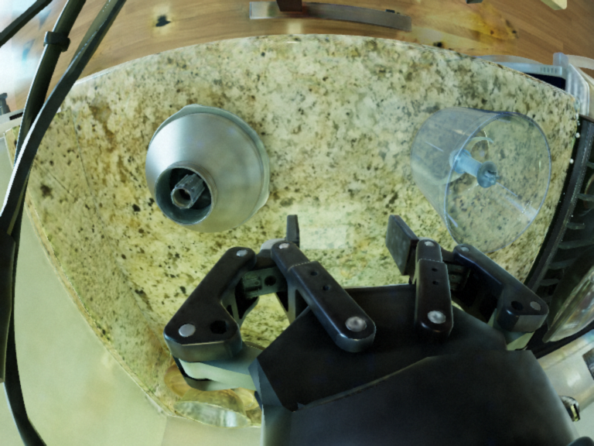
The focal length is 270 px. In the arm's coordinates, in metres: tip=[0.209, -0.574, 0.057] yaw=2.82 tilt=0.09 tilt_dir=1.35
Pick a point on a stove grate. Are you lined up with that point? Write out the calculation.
Stove grate: at (585, 148)
Going straight down, the gripper lands at: (323, 164)
Error right in the picture ~ 0.429 m
Error up in the picture ~ 0.076 m
Picture right, in the arm's axes = (cos(yaw), sin(yaw)) = (cos(2.82), sin(2.82)) = (-0.949, 0.316)
Picture up, in the arm's axes = (-sin(yaw), cos(yaw)) = (-0.316, -0.949)
Move = error right * picture right + error up * picture up = 0.429 * (-0.949, 0.316) + 0.076 * (-0.316, -0.949) = (-0.431, 0.063) m
Target = tip + move = (0.209, -0.574) + (-0.431, 0.063) = (-0.222, -0.511) m
Distance to move = sqrt((-0.431)**2 + 0.063**2) = 0.436 m
Lined up (within 0.02 m)? 0.436 >= 0.02, so no
